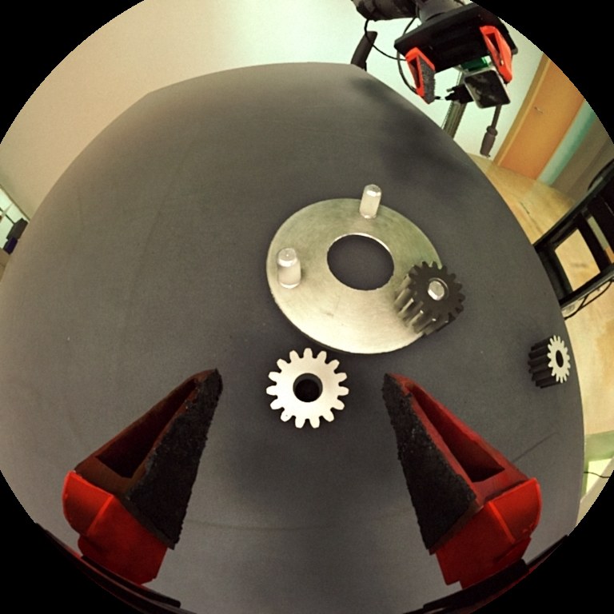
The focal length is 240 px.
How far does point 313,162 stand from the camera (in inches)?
9.22

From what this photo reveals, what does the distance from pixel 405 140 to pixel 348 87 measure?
31.1 cm

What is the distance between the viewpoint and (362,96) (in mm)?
366

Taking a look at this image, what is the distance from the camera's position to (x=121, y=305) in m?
0.162

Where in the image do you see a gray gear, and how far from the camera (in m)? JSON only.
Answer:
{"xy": [551, 367], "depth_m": 0.117}

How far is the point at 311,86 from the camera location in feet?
1.285

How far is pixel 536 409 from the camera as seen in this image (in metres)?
0.124

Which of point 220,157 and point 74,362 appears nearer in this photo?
point 74,362

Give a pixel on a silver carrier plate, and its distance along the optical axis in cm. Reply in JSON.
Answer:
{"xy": [320, 308], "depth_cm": 15.3}

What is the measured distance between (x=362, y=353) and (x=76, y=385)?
237 millimetres

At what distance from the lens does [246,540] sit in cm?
9.6

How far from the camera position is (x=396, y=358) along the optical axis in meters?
0.148

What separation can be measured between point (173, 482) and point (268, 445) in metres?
0.096

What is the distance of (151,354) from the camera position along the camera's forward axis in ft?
0.479

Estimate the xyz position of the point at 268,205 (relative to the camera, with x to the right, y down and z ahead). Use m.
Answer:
(-0.035, -0.093, 0.204)

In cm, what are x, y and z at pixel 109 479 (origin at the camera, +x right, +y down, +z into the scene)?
(-3.7, 3.2, 2.6)

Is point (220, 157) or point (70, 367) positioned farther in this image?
point (220, 157)

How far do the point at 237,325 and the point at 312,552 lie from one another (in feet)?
0.532

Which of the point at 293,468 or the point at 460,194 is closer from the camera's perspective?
the point at 293,468
